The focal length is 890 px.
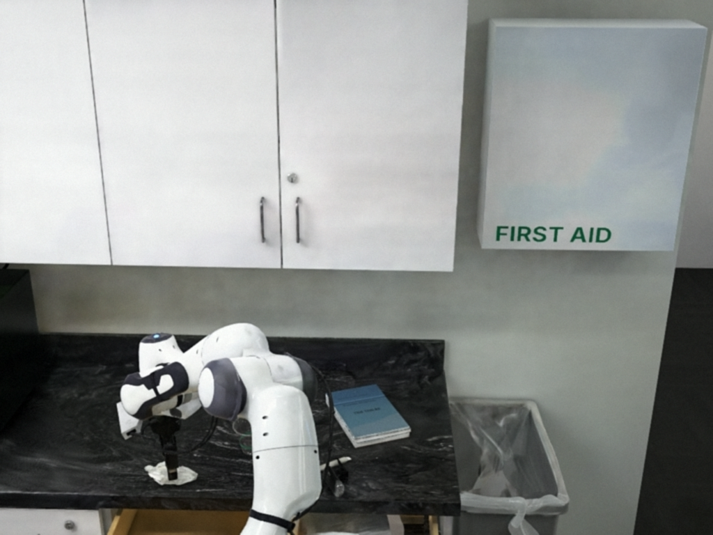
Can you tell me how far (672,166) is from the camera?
219.8 centimetres

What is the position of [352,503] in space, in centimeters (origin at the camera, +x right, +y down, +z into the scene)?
(-0.9, 54.3, 205.4)

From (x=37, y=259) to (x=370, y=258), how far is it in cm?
80.4

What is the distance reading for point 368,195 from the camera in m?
2.065

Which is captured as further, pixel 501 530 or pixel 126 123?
pixel 501 530

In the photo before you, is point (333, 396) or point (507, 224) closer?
point (507, 224)

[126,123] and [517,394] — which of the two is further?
[517,394]

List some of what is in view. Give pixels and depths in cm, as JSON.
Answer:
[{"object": "blue book", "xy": [377, 412], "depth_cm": 234.7}]

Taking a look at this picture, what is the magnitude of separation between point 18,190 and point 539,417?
1.525 meters

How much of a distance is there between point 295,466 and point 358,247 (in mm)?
776

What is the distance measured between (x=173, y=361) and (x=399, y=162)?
26.99 inches

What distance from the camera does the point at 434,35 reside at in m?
1.920

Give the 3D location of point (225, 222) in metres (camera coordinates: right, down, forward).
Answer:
(-0.308, -0.106, 2.103)

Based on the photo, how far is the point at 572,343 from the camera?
2565mm

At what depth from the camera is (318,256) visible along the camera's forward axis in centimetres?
212.8

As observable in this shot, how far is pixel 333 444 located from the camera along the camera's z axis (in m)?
2.260

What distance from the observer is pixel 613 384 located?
8.573 ft

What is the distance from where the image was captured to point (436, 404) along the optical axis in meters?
2.437
